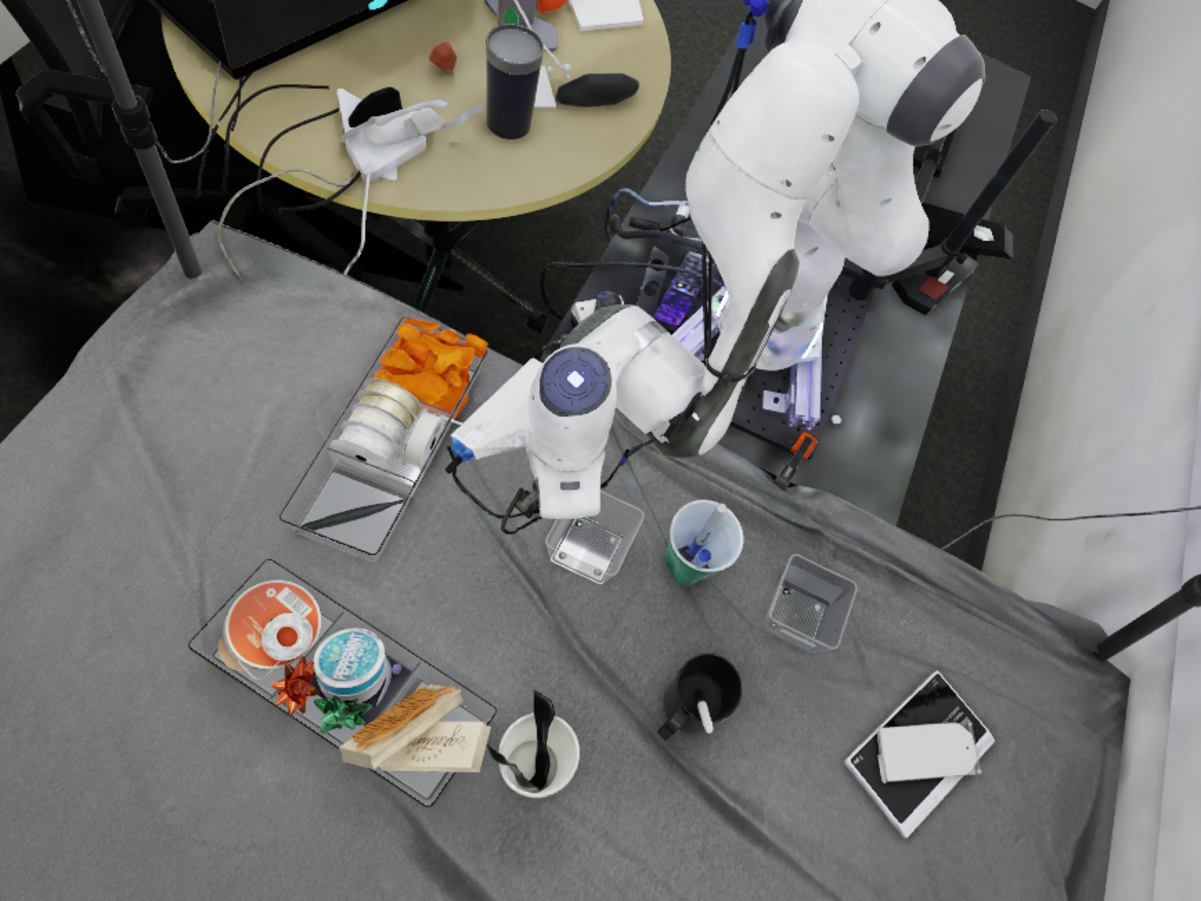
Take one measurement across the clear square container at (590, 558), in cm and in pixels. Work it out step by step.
True size ≈ 11.5 cm
Edges: (573, 572), (610, 495)
Apparent size = sqrt((610 - 573)^2 + (572 - 495)^2) = 85 px
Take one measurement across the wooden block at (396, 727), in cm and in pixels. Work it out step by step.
True size ≈ 13.5 cm
Edges: (350, 762), (451, 686)
Apparent size = sqrt((451 - 350)^2 + (762 - 686)^2) = 126 px
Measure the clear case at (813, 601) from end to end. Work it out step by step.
True size ≈ 11.3 cm
Edges: (794, 646), (828, 570)
Apparent size = sqrt((828 - 794)^2 + (646 - 570)^2) = 83 px
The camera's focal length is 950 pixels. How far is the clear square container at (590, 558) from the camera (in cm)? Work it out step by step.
Distance = focal length * true size / apparent size = 950 * 11.5 / 85 = 128.5 cm
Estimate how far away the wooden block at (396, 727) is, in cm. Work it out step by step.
Distance = focal length * true size / apparent size = 950 * 13.5 / 126 = 101.8 cm
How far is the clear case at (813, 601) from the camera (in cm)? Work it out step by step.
Distance = focal length * true size / apparent size = 950 * 11.3 / 83 = 129.3 cm
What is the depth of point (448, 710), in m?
1.11
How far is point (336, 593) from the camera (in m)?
1.19
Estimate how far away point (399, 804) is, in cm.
109.3
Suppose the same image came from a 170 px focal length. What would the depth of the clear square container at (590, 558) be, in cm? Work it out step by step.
Distance = focal length * true size / apparent size = 170 * 11.5 / 85 = 23.0 cm
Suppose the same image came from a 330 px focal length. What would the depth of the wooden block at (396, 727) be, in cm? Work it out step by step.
Distance = focal length * true size / apparent size = 330 * 13.5 / 126 = 35.4 cm
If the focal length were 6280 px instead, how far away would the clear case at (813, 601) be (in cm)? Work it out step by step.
Distance = focal length * true size / apparent size = 6280 * 11.3 / 83 = 855.0 cm
